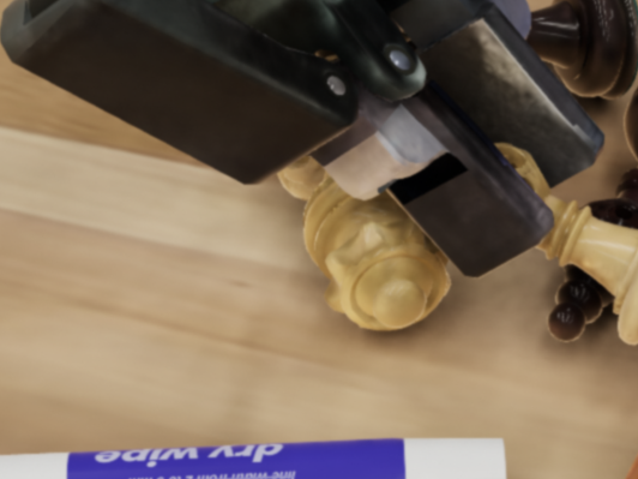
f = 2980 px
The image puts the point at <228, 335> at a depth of 59.0 cm.
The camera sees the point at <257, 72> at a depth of 50.7 cm.
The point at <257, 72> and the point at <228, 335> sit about 9.5 cm from each other.
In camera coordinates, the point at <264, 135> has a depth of 52.0 cm.
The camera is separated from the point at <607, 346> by 58.2 cm.
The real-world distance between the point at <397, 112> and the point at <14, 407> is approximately 9.9 cm.
